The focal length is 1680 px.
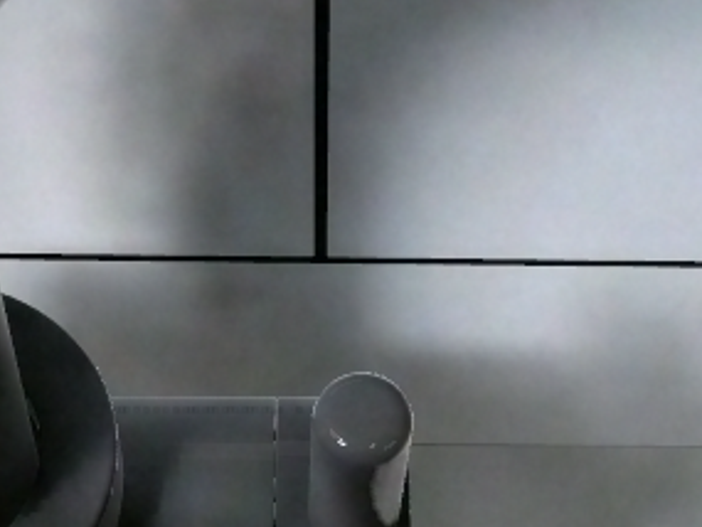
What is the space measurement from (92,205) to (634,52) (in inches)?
1.99

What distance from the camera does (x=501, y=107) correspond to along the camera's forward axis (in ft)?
0.462

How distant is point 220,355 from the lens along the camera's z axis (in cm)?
17.2

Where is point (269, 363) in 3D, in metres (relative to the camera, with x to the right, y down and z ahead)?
(-0.008, 0.010, 0.173)

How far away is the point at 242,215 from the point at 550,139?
0.095ft

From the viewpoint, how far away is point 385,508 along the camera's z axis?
126 millimetres

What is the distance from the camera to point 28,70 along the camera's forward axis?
137mm

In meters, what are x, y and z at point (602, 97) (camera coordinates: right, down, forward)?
(0.021, -0.014, 0.140)

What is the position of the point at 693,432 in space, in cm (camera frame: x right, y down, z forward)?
(3.7, 1.8, 18.4)

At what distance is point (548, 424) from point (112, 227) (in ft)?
0.183

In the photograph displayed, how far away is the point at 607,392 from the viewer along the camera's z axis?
0.582 feet

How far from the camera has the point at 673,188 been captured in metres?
0.150

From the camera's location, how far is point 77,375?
0.134 meters

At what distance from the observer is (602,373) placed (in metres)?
0.174

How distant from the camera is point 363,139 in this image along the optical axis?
0.473 feet
